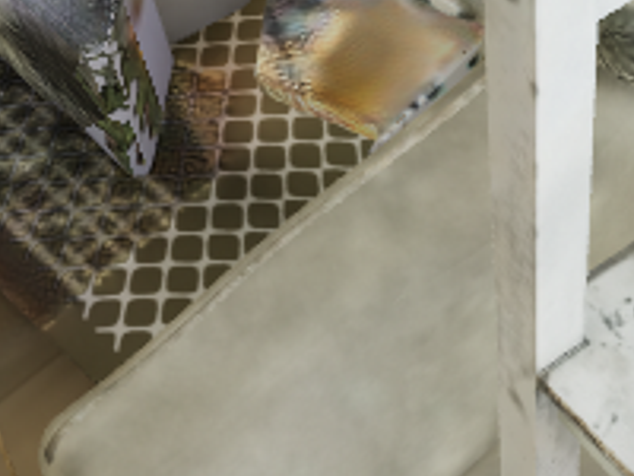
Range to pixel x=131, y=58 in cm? Pixel x=131, y=58 sits about 154 cm away.
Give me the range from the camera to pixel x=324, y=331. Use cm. 83 cm, roughly.
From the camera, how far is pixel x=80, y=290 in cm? It's 153 cm away.
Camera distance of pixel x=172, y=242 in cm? 155 cm or so.
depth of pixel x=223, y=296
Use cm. Close to 82 cm.
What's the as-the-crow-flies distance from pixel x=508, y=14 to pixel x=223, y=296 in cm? Around 36 cm.
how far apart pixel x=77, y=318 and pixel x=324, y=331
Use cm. My estimate is 73 cm.
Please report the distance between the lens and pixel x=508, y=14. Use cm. The depth is 51 cm.
